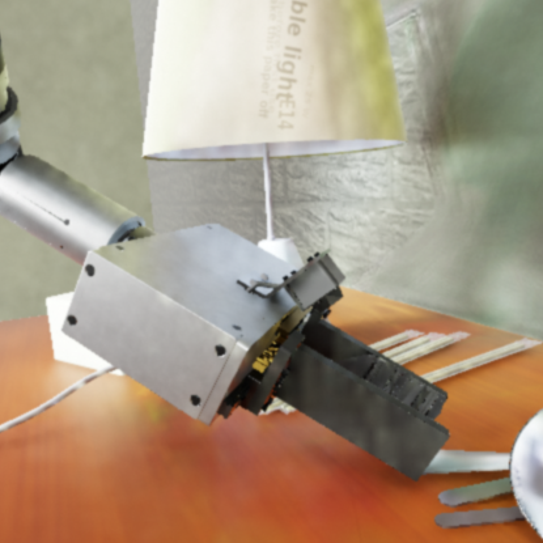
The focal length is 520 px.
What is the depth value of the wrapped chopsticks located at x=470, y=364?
39.9 cm
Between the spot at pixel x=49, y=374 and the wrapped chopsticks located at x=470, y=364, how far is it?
34.6 cm
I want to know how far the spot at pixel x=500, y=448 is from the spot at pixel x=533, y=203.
27.8 cm
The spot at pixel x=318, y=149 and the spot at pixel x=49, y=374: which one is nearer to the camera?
the spot at pixel x=49, y=374
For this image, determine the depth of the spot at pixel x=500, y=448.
28.3 cm
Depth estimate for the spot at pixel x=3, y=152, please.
29.7 cm
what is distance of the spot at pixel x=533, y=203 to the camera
48.5 cm
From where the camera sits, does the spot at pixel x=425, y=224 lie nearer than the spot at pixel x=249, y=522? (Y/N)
N
